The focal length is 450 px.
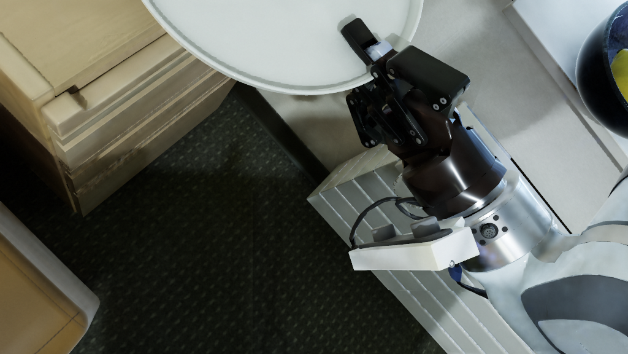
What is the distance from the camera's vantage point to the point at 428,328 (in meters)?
1.086

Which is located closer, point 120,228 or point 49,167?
point 49,167

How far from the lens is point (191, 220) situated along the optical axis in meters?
1.084

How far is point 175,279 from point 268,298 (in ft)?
0.763

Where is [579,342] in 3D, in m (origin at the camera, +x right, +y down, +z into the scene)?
(0.186, 0.116, 0.316)

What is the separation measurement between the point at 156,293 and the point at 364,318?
0.546m

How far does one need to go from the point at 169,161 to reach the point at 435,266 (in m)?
0.904

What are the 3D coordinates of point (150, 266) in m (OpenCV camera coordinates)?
(-0.372, 0.203, 1.025)

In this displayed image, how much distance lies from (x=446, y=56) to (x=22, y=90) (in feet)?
1.826

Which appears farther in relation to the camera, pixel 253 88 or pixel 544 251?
pixel 253 88

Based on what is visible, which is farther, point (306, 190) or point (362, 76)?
point (306, 190)

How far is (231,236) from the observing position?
1115 millimetres

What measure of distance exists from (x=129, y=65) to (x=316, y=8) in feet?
0.598

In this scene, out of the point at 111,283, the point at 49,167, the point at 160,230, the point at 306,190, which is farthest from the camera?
the point at 306,190

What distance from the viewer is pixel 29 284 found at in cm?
34.9

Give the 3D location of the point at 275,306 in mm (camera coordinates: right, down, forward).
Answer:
(-97, 324, 1125)

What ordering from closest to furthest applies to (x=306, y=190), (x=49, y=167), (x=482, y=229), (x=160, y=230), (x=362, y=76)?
(x=482, y=229) < (x=362, y=76) < (x=49, y=167) < (x=160, y=230) < (x=306, y=190)

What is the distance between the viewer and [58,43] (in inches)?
14.35

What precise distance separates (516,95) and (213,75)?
449mm

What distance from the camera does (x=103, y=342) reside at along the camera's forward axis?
3.137ft

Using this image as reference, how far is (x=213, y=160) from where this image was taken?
3.725 feet

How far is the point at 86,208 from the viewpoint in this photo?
0.842 meters

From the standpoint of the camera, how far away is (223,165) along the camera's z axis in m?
1.144
